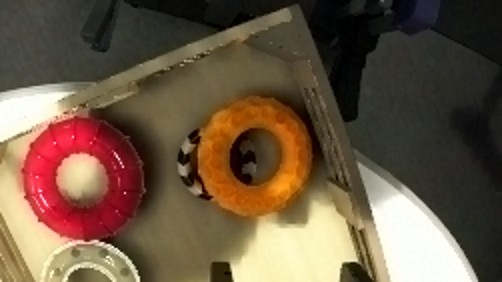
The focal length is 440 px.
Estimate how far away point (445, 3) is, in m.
0.329
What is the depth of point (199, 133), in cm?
32.4
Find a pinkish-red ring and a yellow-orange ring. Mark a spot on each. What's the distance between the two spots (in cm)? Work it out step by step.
Pinkish-red ring: at (47, 211), depth ≈ 30.9 cm
Yellow-orange ring: at (217, 141), depth ≈ 30.1 cm
Gap in the image plane ≈ 13.6 cm
Depth gap = 30.9 − 30.1 = 0.8 cm
Total distance = √(gap in the image plane² + depth gap²) = √(13.6² + 0.8²) = 13.6 cm
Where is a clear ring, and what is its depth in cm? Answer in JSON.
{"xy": [85, 253], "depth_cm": 32.1}
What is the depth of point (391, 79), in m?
1.414
